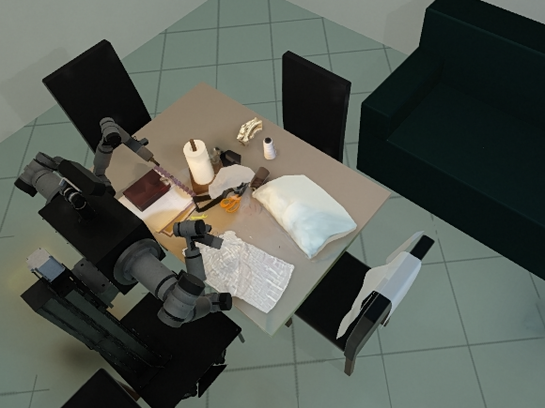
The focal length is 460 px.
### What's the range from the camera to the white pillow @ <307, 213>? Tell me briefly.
Close to 1.87 m.

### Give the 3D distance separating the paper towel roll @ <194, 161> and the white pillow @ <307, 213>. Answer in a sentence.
It comes to 0.52 m.

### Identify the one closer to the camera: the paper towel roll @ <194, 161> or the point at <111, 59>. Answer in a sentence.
I'd say the paper towel roll @ <194, 161>.

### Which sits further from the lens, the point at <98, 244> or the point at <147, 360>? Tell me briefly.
Farther: the point at <147, 360>

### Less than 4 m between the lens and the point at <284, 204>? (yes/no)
yes

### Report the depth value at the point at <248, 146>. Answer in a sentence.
The camera is 2.22 m from the point at <248, 146>.

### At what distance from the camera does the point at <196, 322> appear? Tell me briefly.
Around 2.26 m.

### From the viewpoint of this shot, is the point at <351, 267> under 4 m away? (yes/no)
yes

